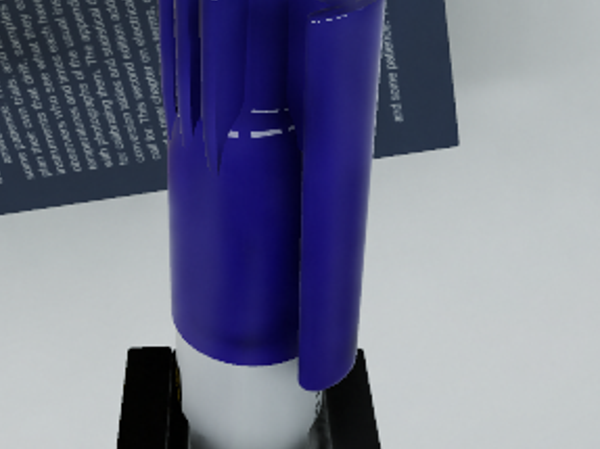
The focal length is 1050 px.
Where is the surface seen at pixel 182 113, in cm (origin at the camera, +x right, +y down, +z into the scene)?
(-0.9, -0.9, 8.3)

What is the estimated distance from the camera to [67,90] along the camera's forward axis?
25.1cm

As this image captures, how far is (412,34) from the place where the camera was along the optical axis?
0.802 ft

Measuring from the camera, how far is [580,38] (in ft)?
0.984

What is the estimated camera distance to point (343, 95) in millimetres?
77

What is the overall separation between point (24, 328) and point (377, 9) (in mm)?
311

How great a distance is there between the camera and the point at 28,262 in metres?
0.345

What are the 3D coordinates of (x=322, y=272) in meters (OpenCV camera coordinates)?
(0.002, 0.004, 0.087)

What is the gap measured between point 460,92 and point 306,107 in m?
0.239

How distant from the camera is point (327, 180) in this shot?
81mm

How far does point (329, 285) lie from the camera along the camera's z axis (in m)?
0.088

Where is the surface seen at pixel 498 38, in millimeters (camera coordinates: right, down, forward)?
(56, -53, 299)

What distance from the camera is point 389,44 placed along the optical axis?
246 mm

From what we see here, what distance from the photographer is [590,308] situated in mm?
366

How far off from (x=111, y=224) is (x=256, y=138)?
26.1 centimetres
